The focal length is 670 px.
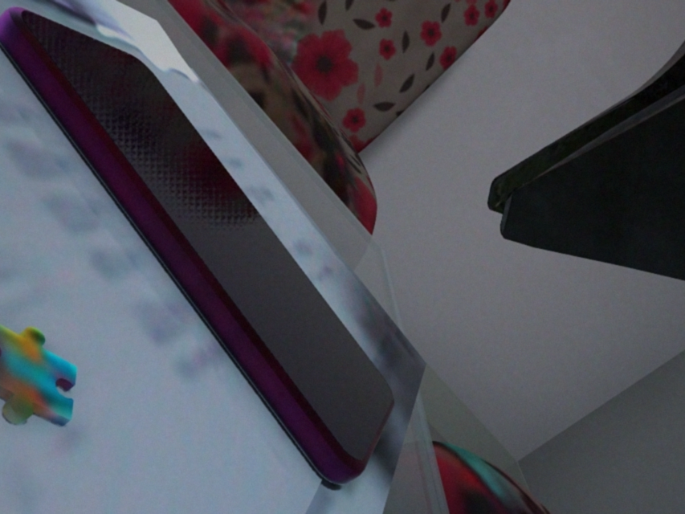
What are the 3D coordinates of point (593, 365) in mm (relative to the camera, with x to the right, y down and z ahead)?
(720, 309, 1902)

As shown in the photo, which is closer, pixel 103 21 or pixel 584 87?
pixel 103 21

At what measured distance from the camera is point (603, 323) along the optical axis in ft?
6.08

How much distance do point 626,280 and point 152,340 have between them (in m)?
1.84

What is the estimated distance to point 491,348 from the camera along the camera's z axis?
1868 mm

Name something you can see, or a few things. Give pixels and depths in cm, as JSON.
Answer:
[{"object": "black phone", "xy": [247, 283], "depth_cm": 20.5}]

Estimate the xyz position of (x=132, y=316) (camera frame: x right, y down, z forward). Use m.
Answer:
(-0.050, 0.014, 0.160)

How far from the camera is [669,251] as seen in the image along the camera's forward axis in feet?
0.49

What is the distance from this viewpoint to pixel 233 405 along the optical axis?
171 mm

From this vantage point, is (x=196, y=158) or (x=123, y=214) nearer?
(x=123, y=214)

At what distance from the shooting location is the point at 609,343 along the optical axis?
6.159 ft

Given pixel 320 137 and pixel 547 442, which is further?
pixel 547 442

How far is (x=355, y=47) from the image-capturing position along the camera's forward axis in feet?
4.02

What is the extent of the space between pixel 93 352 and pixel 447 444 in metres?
0.45

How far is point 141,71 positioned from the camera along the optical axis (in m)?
0.26

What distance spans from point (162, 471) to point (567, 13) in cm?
163.5

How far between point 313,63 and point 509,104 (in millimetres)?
611

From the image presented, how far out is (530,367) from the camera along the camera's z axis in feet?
6.22
